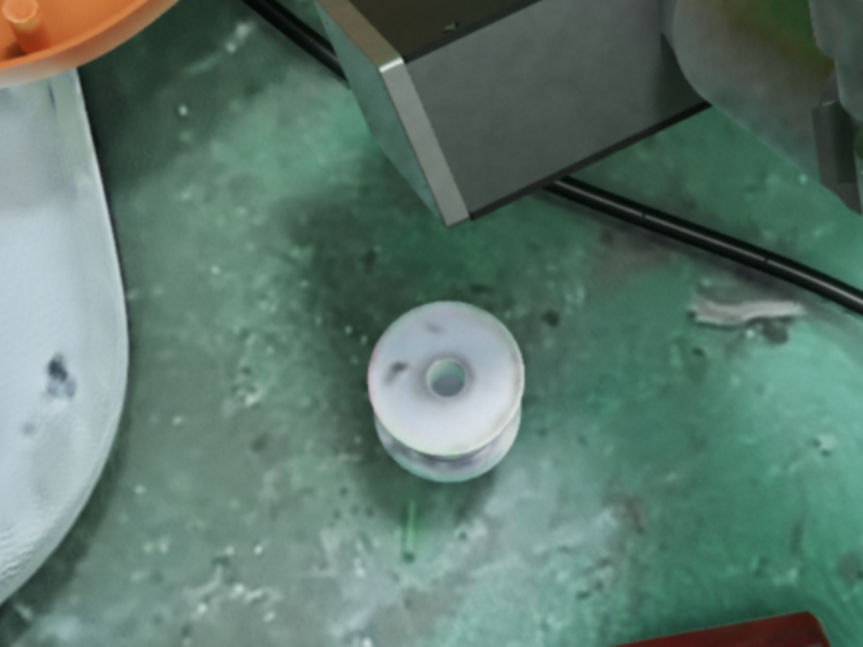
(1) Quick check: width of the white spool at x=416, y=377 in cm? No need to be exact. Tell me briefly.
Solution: That'd be about 4 cm.
